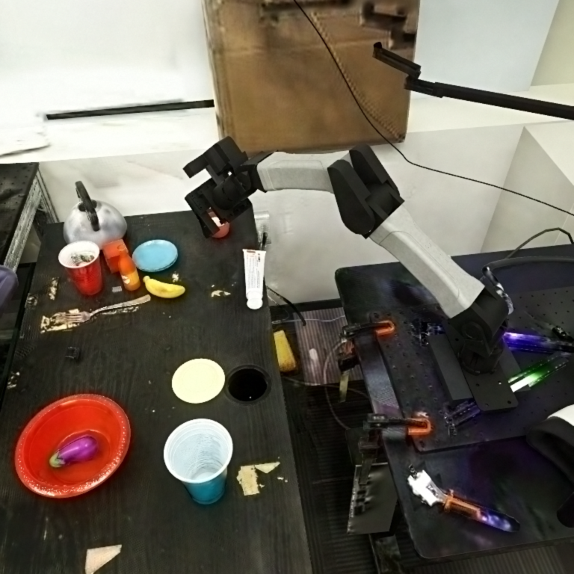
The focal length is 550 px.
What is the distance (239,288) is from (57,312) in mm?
375

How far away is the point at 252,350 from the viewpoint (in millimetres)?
1063

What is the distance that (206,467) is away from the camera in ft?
2.941

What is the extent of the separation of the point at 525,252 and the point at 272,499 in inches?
30.96

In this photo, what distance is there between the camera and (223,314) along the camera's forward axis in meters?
1.125

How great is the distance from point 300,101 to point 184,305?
0.661 metres

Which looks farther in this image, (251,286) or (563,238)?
(563,238)

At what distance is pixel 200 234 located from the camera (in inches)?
50.94

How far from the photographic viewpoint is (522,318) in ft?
3.563

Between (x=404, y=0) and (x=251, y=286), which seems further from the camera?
(x=404, y=0)

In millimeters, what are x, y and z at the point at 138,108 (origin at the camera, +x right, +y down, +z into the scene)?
(-441, -529, 1639)

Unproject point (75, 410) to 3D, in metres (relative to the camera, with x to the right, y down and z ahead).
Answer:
(-0.357, 0.208, 0.930)

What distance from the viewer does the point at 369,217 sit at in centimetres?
88.8

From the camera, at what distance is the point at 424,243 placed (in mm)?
904

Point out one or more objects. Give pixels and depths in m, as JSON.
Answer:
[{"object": "blue plate", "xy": [156, 258], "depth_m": 1.226}, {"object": "blue cup", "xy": [202, 471], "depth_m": 0.894}, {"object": "red cup", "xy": [85, 284], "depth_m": 1.128}, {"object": "yellow round disc", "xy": [209, 374], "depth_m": 1.015}, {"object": "purple eggplant toy", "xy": [69, 452], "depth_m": 0.880}]

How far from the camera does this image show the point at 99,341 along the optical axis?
3.534 ft

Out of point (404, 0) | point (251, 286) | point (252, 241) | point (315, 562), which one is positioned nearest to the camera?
point (251, 286)

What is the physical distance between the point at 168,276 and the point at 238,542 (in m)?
0.583
